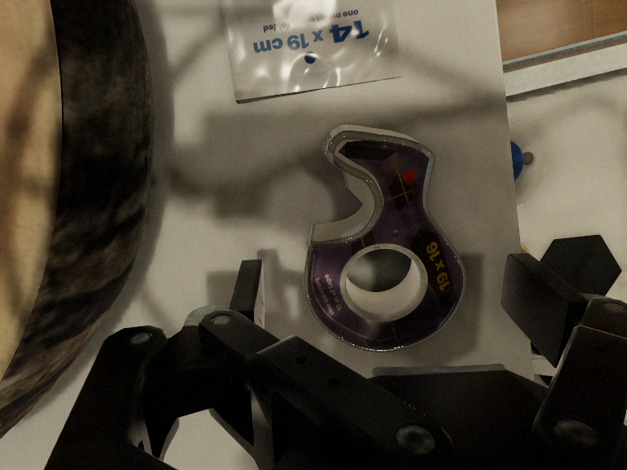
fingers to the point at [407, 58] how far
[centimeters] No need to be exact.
7 cm in a straight line.
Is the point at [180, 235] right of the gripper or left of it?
Pretty sure it's left.
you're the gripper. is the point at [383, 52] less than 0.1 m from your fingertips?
Yep
